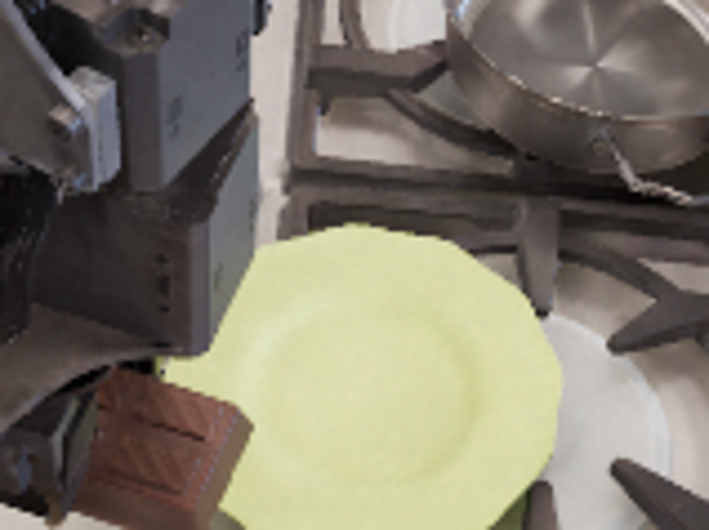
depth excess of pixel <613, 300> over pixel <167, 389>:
11.7 centimeters.
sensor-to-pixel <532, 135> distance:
47.6 centimeters.
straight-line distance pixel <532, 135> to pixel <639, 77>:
5.1 centimeters.
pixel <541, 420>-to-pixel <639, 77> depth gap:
8.6 centimeters.
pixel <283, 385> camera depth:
42.9 centimeters.
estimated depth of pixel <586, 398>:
45.3 centimeters.
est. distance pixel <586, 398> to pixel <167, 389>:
13.2 centimeters.
